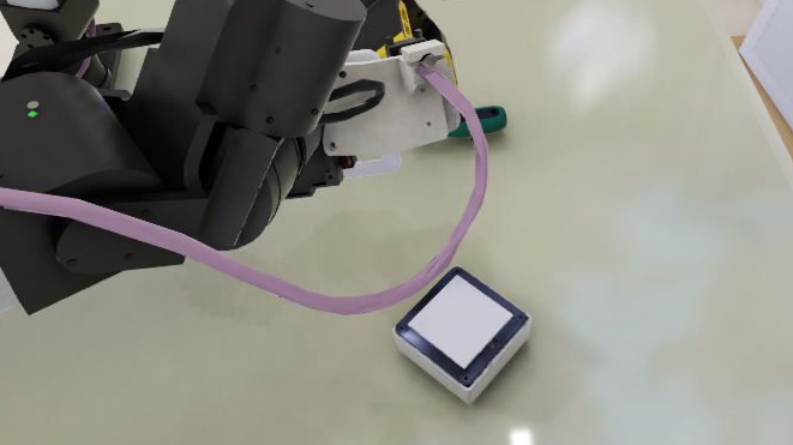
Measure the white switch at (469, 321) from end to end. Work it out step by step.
Actual size ≈ 9.1 cm
Edge pixels: (428, 374), (494, 290)
Size in the image = sqrt((494 - 428)^2 + (374 - 290)^2) = 107 px
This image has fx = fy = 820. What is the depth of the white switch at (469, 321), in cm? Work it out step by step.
Depth = focal length * actual size / size in the image = 820 * 9.1 / 107 = 69.7 cm
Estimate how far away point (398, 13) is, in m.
0.601
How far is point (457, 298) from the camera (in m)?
0.697
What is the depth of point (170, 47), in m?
0.330
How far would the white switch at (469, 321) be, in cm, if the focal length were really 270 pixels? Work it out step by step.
Depth = focal length * actual size / size in the image = 270 * 9.1 / 107 = 23.0 cm
